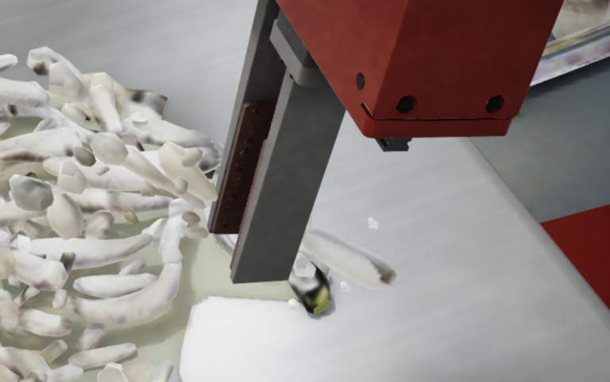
Distance between the surface at 476,202 and the surface at 261,290 please
(in millimetres) Tell me briefly.
As the crow flies, the surface at 476,202 to the surface at 261,290 is 111 millimetres.
Please tell me the depth of the surface at 496,236 as seen from the camera. (in millimetres) Tell me briefly.
From the viewpoint of this photo, the surface at 496,236 is 583 millimetres away.
What depth does the camera see the surface at 77,262 at, in millimetres? Tell me briefly.
The camera is separated from the surface at 77,262 by 558 millimetres.
